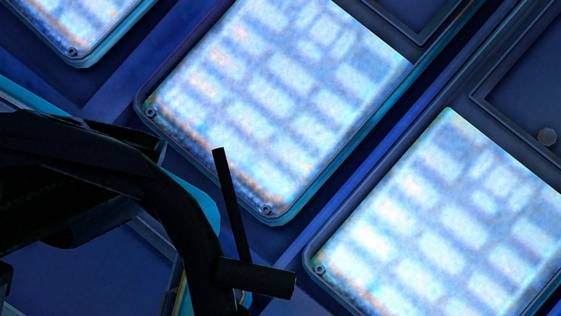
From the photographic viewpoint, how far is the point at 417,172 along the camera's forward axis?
19.67 inches

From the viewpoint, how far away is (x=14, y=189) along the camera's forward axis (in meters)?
0.317

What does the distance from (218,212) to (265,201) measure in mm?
135

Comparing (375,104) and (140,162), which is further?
(375,104)

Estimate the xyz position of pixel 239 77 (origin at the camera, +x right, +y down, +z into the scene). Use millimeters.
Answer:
(-11, -22, 517)

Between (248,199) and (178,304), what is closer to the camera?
(178,304)

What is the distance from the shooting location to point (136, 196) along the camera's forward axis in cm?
25.7

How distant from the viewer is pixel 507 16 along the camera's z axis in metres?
0.506

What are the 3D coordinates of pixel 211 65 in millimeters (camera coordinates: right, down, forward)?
(-19, -25, 519)

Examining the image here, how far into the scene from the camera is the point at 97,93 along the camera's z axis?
519 mm

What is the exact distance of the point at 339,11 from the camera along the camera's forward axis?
0.517m

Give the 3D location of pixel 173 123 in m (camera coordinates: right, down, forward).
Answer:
(-0.029, -0.009, 0.516)

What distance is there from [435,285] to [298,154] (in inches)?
2.02

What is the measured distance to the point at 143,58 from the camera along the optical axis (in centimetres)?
51.9

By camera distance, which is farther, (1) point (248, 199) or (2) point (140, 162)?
(1) point (248, 199)

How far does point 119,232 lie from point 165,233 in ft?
0.044

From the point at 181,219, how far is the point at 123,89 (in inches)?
10.31

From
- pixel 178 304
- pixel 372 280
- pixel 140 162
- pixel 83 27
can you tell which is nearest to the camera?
pixel 140 162

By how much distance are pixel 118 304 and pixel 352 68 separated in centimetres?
8.8

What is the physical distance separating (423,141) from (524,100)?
29 millimetres

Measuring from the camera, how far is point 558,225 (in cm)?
48.9

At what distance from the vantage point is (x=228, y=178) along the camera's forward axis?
0.263 meters

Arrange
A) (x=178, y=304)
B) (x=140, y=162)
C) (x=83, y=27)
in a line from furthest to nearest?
(x=83, y=27), (x=178, y=304), (x=140, y=162)
